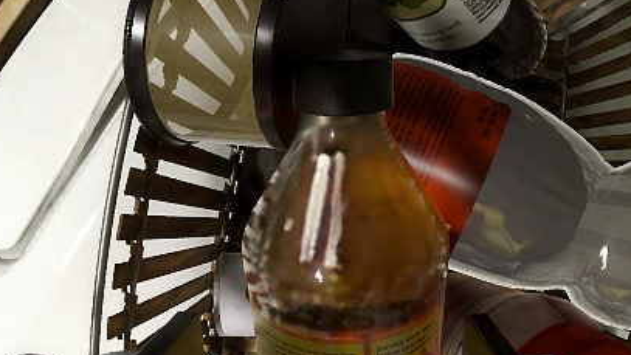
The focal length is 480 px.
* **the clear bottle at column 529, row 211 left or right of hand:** right
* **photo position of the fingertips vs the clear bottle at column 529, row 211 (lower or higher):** lower
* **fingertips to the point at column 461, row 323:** 8 centimetres
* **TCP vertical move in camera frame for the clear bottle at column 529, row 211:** up
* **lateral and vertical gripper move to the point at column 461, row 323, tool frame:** right 6 centimetres / down 2 centimetres
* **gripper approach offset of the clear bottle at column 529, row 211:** 3 centimetres
